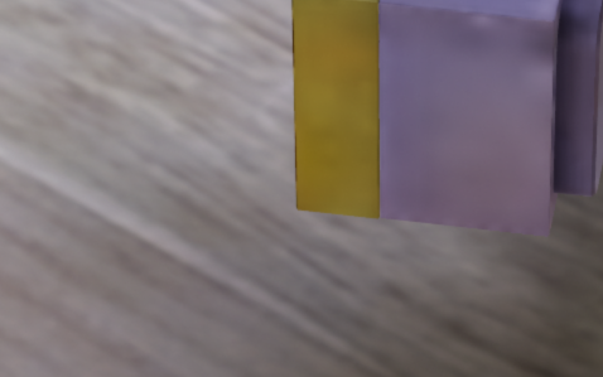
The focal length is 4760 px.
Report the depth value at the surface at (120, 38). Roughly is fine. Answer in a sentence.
The surface at (120, 38) sits about 61 centimetres away.

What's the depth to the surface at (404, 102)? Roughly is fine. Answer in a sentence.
That's 52 centimetres.

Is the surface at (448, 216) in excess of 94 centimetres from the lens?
nope

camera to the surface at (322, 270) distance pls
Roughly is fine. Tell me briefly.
58 centimetres from the camera.

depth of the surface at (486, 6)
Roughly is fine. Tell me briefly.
About 51 centimetres.

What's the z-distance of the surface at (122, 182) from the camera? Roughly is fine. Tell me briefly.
Approximately 59 centimetres.

